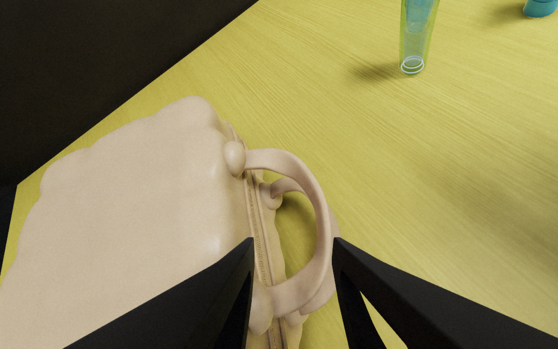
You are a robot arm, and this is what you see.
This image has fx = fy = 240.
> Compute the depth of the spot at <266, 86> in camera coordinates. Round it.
43 cm
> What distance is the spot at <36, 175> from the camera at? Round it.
57 cm
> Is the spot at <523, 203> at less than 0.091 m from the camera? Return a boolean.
false
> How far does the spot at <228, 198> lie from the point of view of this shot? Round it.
18 cm
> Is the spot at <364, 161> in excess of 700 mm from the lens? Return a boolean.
false
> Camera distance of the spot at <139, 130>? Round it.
24 cm
